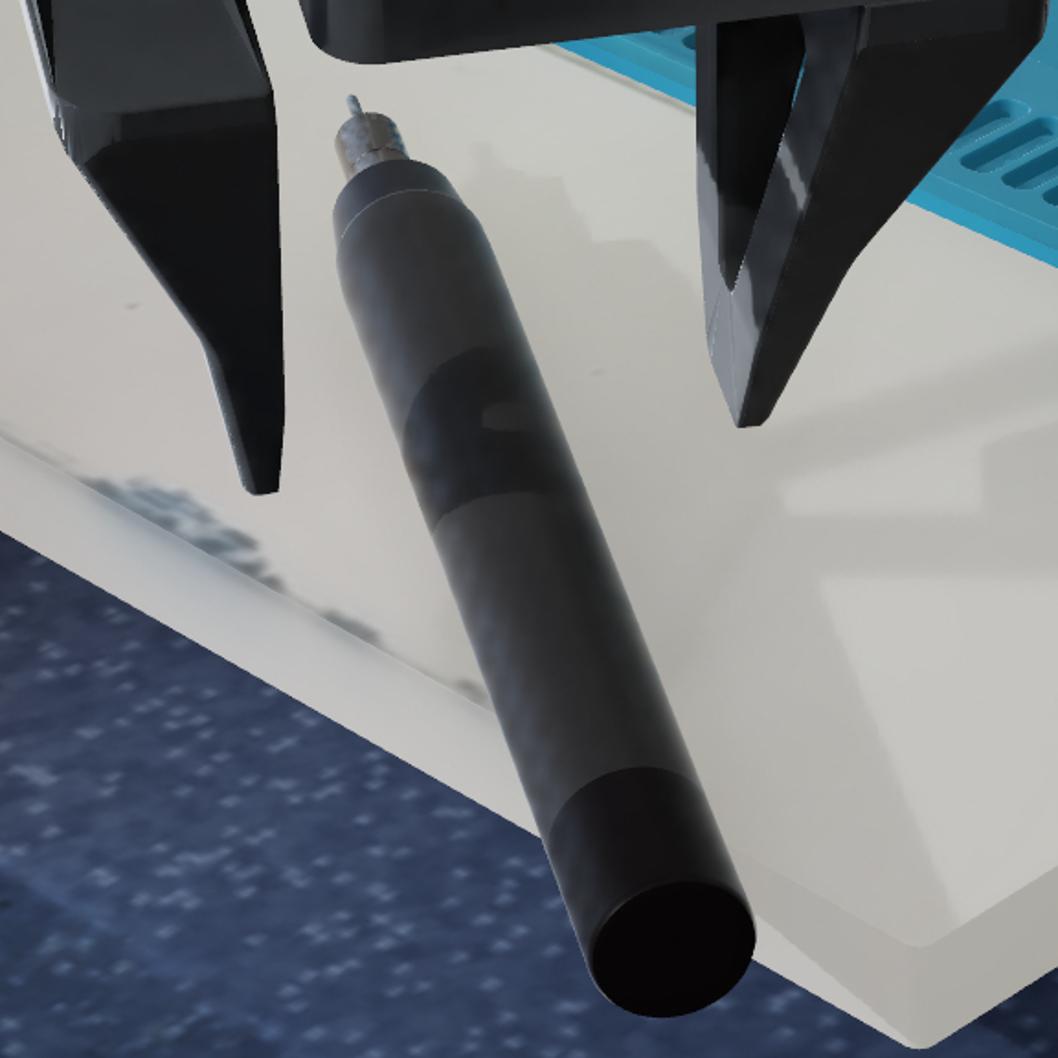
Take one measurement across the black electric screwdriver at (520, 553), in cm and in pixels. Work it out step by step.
Physical span ≈ 1.7 cm
Edges: (446, 581), (600, 524)
Span in pixels = √((600 - 446)² + (581 - 524)²) = 164 px
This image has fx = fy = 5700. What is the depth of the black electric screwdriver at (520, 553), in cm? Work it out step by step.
Distance = focal length · physical span / span in pixels = 5700 · 1.7 / 164 = 59.1 cm
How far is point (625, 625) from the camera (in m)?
0.576
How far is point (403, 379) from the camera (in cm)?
62.0
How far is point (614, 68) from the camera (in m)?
0.712
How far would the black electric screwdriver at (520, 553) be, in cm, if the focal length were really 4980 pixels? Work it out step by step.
Distance = focal length · physical span / span in pixels = 4980 · 1.7 / 164 = 51.6 cm
